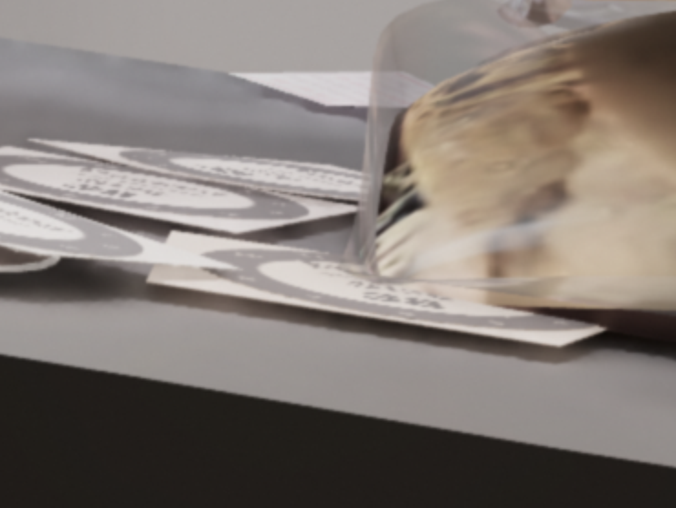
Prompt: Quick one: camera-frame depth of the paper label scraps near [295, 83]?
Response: 78.3 cm

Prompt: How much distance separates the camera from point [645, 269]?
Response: 48.6 cm

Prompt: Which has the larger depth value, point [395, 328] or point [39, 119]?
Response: point [39, 119]

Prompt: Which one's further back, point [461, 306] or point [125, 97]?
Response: point [125, 97]

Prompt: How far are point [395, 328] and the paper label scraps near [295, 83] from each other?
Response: 30.9 cm

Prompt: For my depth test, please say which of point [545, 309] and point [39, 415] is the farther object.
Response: point [545, 309]

